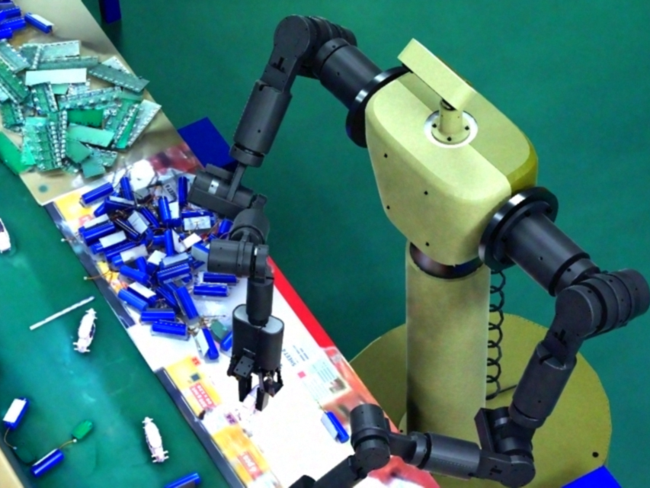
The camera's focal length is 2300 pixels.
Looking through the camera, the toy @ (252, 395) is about 4.20 m away.
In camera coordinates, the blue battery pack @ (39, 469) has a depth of 4.15 m.
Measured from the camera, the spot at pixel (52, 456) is 4.16 m away.
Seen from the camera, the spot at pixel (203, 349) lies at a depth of 4.32 m.
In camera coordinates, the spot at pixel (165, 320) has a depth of 4.35 m.
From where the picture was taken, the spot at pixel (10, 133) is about 4.70 m away.
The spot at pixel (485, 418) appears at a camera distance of 3.98 m.
